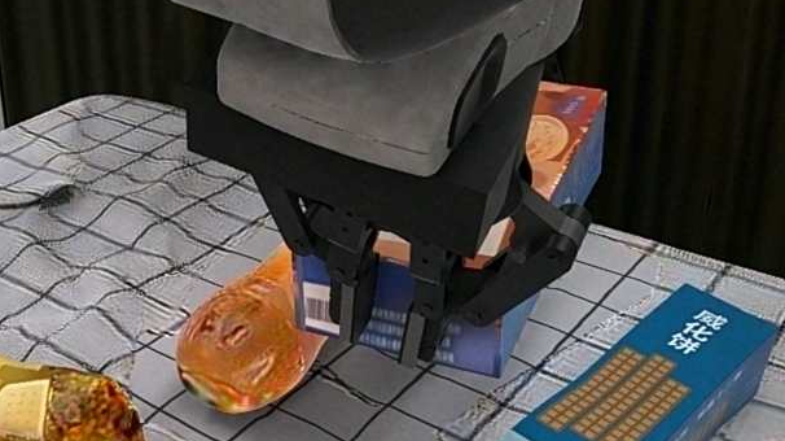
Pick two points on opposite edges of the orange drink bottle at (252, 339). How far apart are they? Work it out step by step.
Physical span ≈ 6.3 cm
Edges: (217, 291), (290, 390)
Apparent span = √((290 - 217)² + (390 - 291)²) = 123 px
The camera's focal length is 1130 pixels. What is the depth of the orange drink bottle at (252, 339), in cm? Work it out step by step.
Distance from the camera = focal length × physical span / apparent span = 1130 × 6.3 / 123 = 57.9 cm
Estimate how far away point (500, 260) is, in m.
0.422
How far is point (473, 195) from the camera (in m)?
0.290
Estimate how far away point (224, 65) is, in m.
0.293
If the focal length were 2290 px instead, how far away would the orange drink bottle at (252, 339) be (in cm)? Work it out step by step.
Distance from the camera = focal length × physical span / apparent span = 2290 × 6.3 / 123 = 117.3 cm
